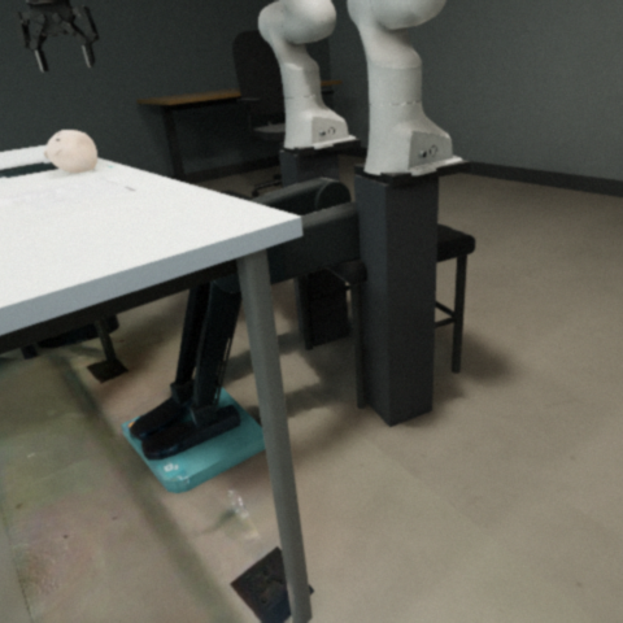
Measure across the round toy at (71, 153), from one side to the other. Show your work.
Real size ≈ 8.3 cm
Edge pixels: (63, 169), (82, 132)
Size in pixels = √((82 − 63)² + (169 − 132)²) = 42 px
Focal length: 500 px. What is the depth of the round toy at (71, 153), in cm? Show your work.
Depth = focal length × real size ÷ size in pixels = 500 × 8.3 ÷ 42 = 98.8 cm
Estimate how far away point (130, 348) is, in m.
1.87
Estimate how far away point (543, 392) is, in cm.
144.5
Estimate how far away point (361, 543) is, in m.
1.05
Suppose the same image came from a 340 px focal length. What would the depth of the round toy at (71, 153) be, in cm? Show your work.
Depth = focal length × real size ÷ size in pixels = 340 × 8.3 ÷ 42 = 67.2 cm
